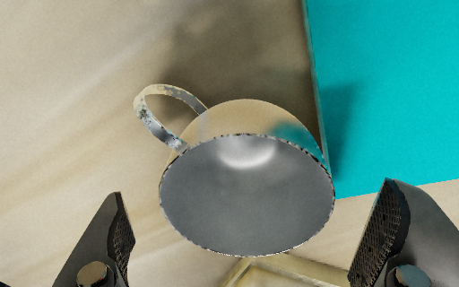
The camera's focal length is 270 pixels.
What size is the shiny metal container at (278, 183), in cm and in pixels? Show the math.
True size ≈ 7.3 cm
Opposite edges: (159, 184), (316, 142)
Size in pixels = √((316 − 159)² + (184 − 142)²) = 163 px
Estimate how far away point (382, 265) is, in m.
0.08
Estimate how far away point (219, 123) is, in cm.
11.0
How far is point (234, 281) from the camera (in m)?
0.24
